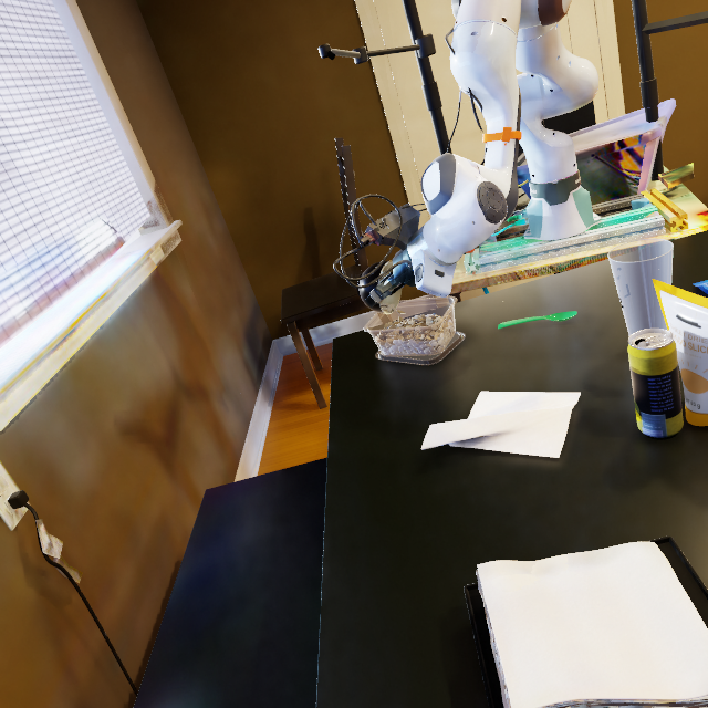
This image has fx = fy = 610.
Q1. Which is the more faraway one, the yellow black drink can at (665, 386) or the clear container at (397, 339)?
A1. the clear container

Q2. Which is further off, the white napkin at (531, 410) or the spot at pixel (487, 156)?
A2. the spot at pixel (487, 156)

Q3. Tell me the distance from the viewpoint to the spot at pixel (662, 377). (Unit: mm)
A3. 773 mm

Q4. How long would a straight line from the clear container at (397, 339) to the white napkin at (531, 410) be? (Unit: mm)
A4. 375 mm

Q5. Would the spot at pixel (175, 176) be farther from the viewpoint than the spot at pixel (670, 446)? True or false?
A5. true

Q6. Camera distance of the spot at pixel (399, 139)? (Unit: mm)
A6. 2936 mm

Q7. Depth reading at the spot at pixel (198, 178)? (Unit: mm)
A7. 2869 mm

